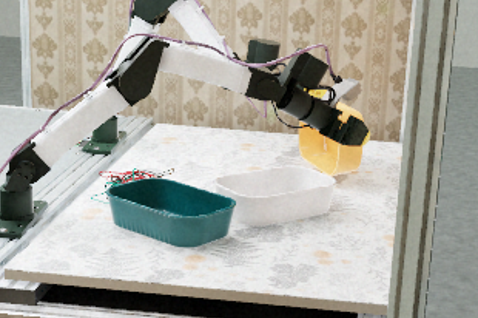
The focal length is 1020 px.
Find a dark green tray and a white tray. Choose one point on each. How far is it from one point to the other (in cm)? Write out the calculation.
Dark green tray: at (173, 209), depth ~ 208.8 cm
White tray: at (307, 184), depth ~ 223.5 cm
Gap across the image ~ 27.6 cm
Depth gap = 223.5 - 208.8 = 14.7 cm
Distance = sqrt(gap across the image**2 + depth gap**2) = sqrt(27.6**2 + 14.7**2) = 31.3 cm
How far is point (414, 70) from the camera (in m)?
1.530
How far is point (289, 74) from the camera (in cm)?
201.9
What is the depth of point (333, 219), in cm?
212.4
